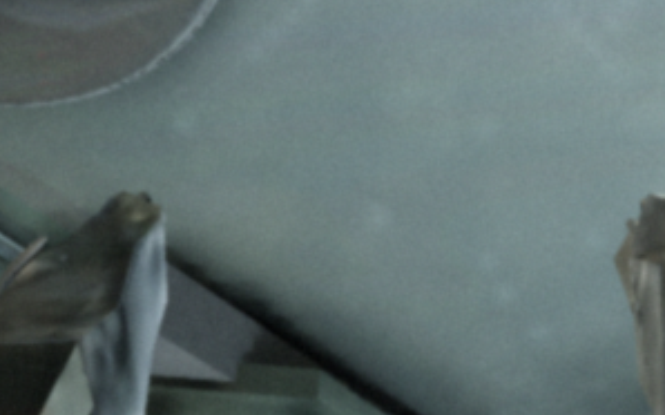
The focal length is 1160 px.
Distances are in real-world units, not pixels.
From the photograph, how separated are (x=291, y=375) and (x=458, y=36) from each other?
0.338 feet

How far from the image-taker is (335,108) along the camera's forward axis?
273 mm

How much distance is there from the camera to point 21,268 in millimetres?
110

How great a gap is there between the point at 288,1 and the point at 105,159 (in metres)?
0.071

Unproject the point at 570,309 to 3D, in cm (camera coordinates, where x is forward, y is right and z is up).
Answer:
(33.0, 6.8, -2.9)

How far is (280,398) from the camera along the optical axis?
301mm

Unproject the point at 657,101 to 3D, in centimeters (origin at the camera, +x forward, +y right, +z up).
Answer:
(26.5, 7.5, 2.5)

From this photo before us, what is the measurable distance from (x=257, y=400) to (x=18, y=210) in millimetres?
80

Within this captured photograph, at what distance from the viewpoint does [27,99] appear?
0.257m

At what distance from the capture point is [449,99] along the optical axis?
0.269 metres

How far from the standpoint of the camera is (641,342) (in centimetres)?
11.9

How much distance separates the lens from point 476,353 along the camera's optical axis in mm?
350

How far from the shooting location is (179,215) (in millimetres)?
307

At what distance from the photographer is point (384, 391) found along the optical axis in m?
0.369

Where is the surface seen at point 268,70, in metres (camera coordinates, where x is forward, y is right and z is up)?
(0.265, -0.014, 0.031)
